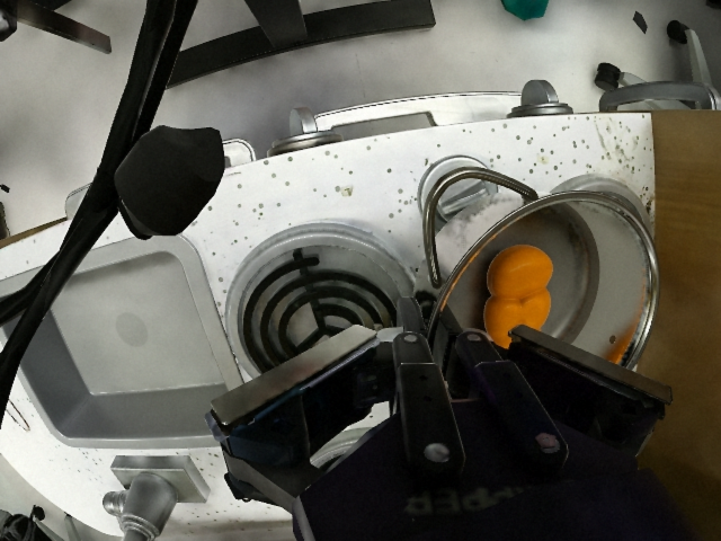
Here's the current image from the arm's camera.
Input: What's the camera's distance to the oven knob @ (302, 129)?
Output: 242 millimetres
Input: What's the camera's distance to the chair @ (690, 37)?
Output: 593 millimetres
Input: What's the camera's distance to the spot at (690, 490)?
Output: 197 millimetres
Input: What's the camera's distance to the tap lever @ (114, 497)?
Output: 249 millimetres
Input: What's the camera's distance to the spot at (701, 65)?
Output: 588 millimetres
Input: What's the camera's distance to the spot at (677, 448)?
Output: 223 millimetres
